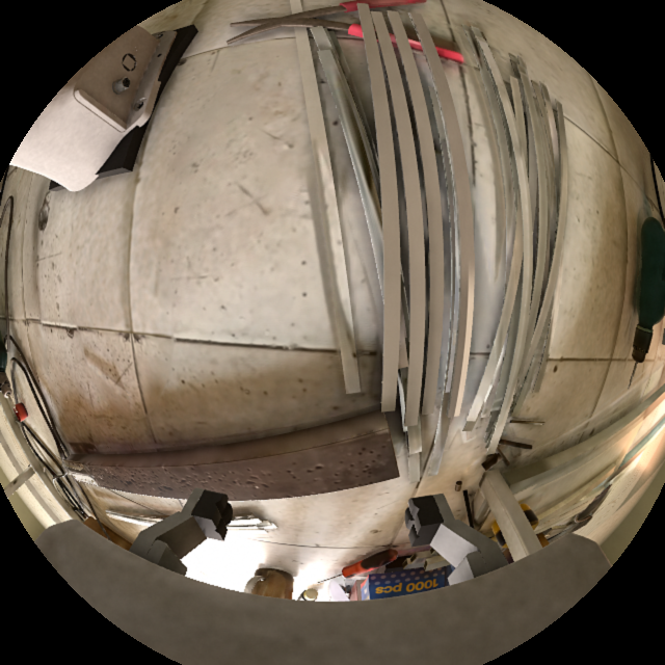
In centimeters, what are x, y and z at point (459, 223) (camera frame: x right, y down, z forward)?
(9.4, -8.0, 15.7)

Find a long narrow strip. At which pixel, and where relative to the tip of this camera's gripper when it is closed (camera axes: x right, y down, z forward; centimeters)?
(500, 390), offset (16.5, -2.1, 10.7)

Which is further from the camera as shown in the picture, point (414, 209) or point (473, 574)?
point (414, 209)

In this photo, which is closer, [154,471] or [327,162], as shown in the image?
[327,162]

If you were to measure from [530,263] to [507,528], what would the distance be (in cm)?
26.2

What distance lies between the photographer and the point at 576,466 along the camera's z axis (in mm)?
207

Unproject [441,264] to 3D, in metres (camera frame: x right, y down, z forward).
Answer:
(0.081, -0.051, 0.171)

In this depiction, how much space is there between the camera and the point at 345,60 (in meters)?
0.13

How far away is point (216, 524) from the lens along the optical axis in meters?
0.07

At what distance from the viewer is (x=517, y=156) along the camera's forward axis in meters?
0.14

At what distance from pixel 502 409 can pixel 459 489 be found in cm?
12.0

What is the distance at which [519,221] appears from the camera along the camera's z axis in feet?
0.52

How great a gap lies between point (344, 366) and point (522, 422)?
219 mm

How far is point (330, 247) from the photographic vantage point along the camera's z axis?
173 mm

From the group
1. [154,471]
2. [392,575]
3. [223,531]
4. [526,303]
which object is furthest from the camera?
[392,575]

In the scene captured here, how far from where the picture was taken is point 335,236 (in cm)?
17.1

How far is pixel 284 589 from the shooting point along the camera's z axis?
0.849ft

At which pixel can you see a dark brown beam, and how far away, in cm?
[310, 466], 18.8 cm

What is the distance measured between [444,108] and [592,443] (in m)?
0.48

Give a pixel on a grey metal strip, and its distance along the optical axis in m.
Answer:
[428,391], 0.201 m
